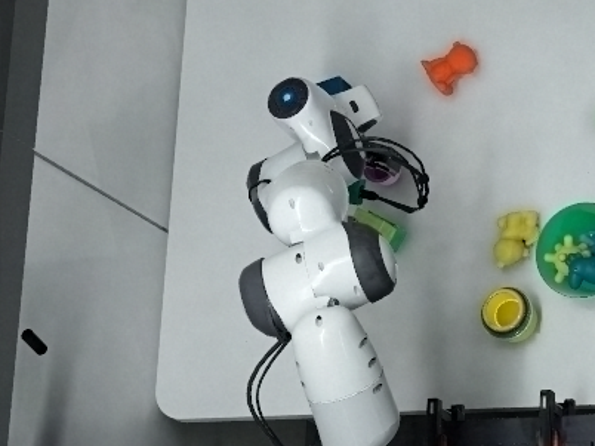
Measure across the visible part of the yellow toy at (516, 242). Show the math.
Actual span ≈ 7.9 cm
Endpoints: (512, 212), (519, 262)
Apparent span = sqrt((519 - 512)^2 + (262 - 212)^2) = 50 px
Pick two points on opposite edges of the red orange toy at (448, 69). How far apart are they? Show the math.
Actual span ≈ 8.1 cm
Endpoints: (430, 80), (475, 55)
Apparent span = sqrt((475 - 430)^2 + (80 - 55)^2) = 51 px
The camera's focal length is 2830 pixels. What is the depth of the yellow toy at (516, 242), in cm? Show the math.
Distance = focal length * actual span / apparent span = 2830 * 7.9 / 50 = 447.1 cm
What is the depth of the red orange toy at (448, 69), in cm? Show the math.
Distance = focal length * actual span / apparent span = 2830 * 8.1 / 51 = 449.5 cm
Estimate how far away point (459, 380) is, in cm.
441.0
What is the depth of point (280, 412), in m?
4.50
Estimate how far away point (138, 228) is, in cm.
456.3
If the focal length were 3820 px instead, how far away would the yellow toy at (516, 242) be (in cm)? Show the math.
Distance = focal length * actual span / apparent span = 3820 * 7.9 / 50 = 603.6 cm
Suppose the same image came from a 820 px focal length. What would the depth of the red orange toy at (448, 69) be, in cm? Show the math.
Distance = focal length * actual span / apparent span = 820 * 8.1 / 51 = 130.2 cm
